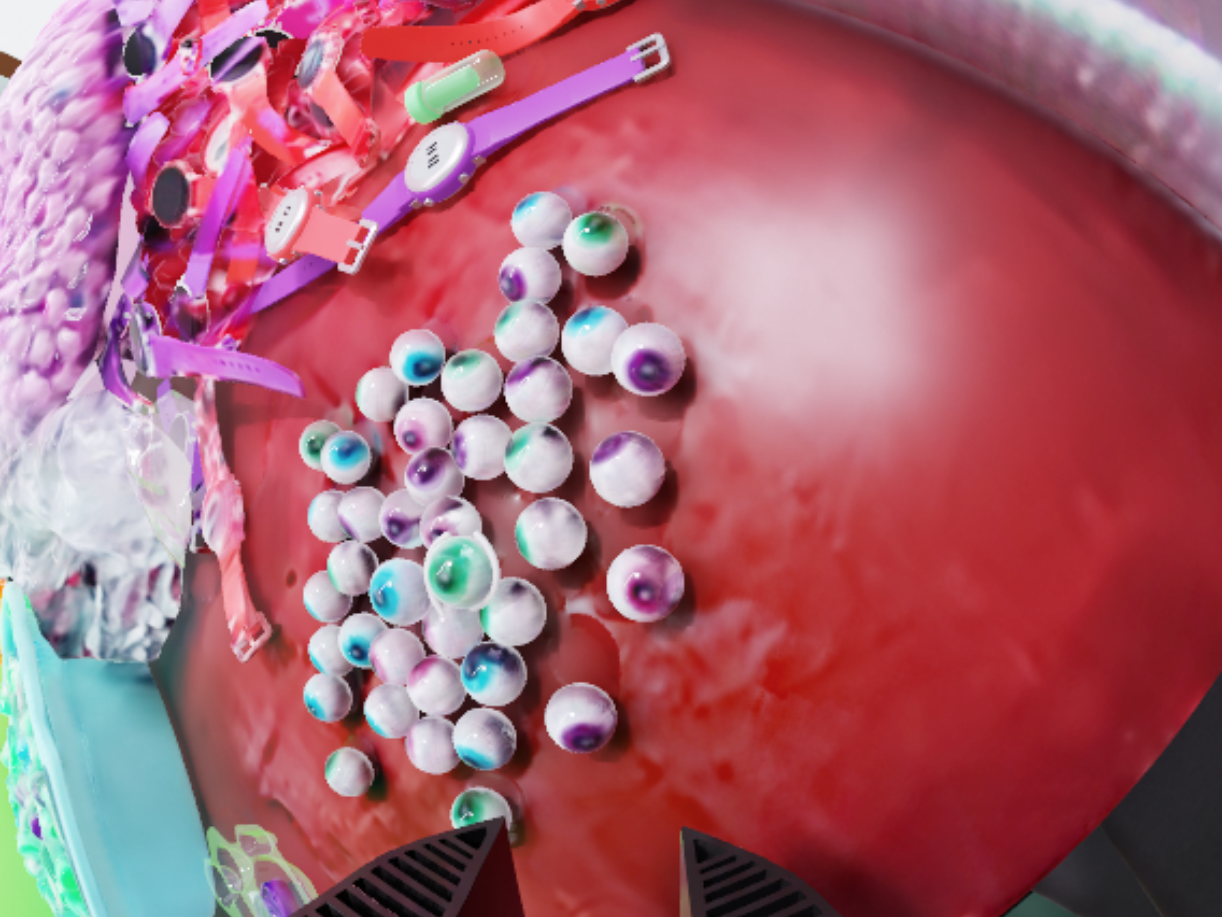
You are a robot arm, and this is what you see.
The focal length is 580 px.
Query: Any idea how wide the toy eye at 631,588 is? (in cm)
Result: 1.8 cm
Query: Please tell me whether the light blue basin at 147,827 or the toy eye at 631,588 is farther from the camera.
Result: The light blue basin
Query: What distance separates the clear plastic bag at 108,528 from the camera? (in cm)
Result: 19.6 cm
